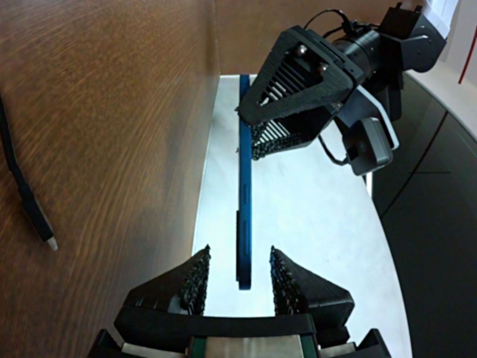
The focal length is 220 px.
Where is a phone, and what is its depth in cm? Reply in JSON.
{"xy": [244, 181], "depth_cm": 13.6}
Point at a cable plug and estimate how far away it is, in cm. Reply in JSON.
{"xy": [28, 203], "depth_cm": 5.4}
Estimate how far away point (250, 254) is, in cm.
12.7
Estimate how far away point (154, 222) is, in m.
0.20
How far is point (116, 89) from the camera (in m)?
0.13
